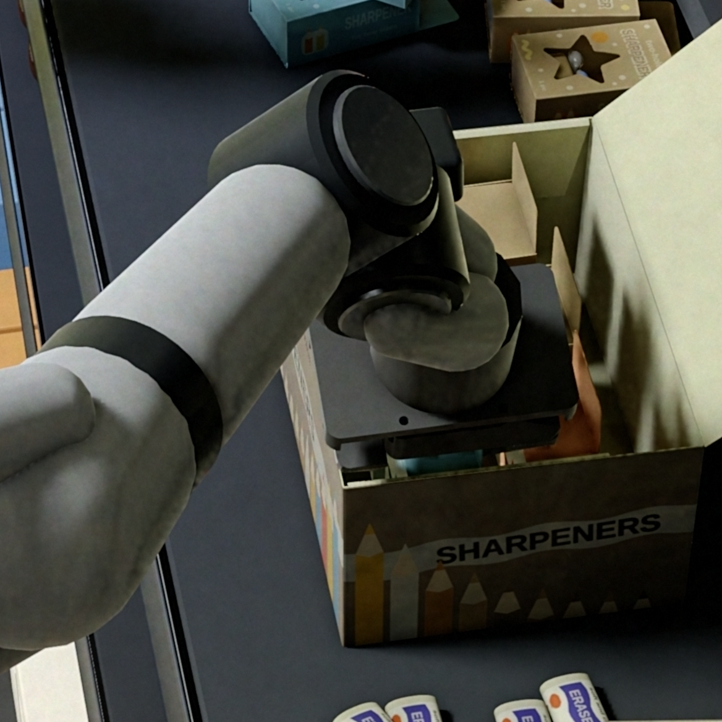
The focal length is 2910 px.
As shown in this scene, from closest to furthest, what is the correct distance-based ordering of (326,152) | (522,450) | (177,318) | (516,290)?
(177,318) < (326,152) < (516,290) < (522,450)

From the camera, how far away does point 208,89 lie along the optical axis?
1502mm

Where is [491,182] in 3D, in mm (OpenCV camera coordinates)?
(60, -82, 1337)

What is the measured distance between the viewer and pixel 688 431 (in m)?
1.214

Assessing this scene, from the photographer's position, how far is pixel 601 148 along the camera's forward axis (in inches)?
52.14

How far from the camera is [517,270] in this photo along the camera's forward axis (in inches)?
46.44

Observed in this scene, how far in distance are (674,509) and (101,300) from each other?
38.7cm

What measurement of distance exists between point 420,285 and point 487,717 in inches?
9.84

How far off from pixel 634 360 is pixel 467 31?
30.0 centimetres

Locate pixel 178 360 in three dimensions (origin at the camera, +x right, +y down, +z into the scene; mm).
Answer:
(-55, 0, 877)

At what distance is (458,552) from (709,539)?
0.138 meters

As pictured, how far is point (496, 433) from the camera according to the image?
46.06 inches

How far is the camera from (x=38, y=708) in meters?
2.104

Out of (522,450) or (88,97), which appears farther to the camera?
(88,97)

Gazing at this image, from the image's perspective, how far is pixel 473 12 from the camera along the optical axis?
1.549 meters

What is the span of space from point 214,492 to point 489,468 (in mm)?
171

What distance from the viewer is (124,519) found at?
2.713 feet

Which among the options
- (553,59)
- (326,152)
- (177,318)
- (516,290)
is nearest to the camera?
(177,318)

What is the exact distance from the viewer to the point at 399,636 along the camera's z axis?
4.084 feet

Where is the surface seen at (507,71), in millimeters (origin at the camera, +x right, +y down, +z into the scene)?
(76, -151, 1515)

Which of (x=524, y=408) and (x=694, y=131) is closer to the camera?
(x=524, y=408)

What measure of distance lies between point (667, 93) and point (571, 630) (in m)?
0.248

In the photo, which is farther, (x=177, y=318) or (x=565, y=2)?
(x=565, y=2)
